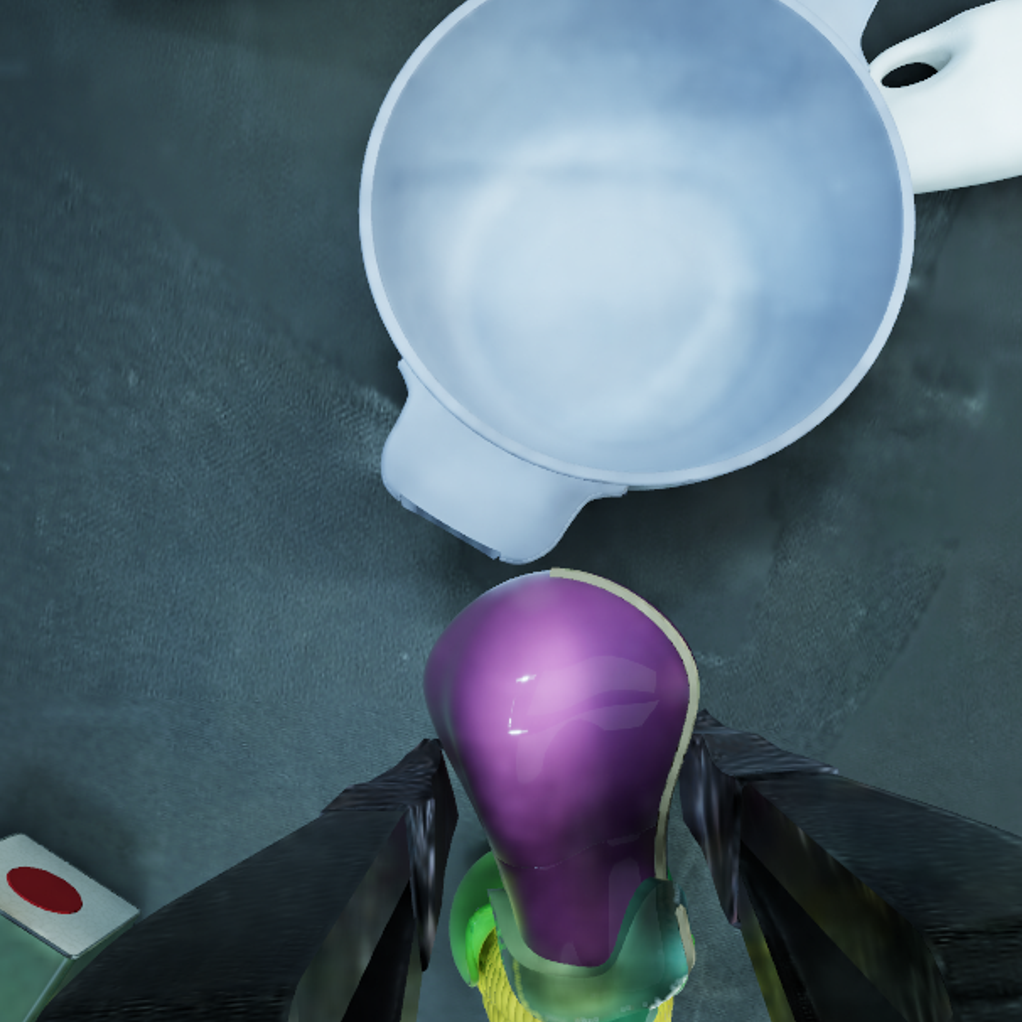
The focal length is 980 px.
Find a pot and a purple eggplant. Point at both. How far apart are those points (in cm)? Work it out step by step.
Pot: at (660, 177), depth ≈ 26.0 cm
Purple eggplant: at (582, 700), depth ≈ 12.9 cm
Offset across the image ≈ 12.3 cm
Depth offset = 26.0 − 12.9 = 13.1 cm
Total distance = √(offset across the image² + depth offset²) = √(12.3² + 13.1²) = 18.0 cm
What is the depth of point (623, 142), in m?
0.255
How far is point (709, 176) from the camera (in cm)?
25.6
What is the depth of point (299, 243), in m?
0.262
